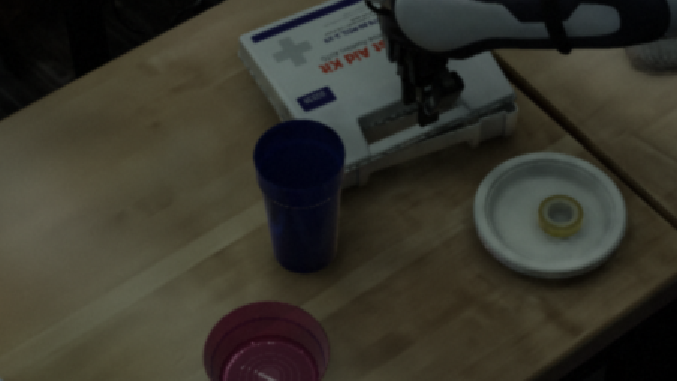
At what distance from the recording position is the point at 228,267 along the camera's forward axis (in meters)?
1.821

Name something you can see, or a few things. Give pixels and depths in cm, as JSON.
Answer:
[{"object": "blue cup", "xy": [307, 198], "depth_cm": 170.1}, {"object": "round white dish", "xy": [601, 236], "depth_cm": 181.9}, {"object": "yellow tape roll", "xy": [550, 204], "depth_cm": 183.0}, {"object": "pink bowl", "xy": [276, 377], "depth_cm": 173.2}]

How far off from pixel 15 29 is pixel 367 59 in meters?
1.563

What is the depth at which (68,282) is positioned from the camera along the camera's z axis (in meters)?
1.814

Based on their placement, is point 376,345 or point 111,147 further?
point 111,147

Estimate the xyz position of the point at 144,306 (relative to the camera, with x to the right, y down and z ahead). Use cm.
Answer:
(-19.2, 11.5, 179.4)

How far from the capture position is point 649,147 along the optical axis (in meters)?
1.907

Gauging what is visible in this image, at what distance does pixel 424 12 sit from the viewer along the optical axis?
1518 millimetres

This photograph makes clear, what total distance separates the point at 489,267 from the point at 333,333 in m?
0.174

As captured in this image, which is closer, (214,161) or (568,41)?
(568,41)

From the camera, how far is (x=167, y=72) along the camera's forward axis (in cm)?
198.8

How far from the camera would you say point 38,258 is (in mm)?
1834

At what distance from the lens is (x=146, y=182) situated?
6.209 ft

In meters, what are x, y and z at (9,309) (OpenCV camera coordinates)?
(-0.326, 0.118, 1.795)

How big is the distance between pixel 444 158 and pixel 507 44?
1.343 feet

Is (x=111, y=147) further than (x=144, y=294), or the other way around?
(x=111, y=147)

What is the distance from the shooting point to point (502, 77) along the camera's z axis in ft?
6.226

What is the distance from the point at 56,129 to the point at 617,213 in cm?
60.3
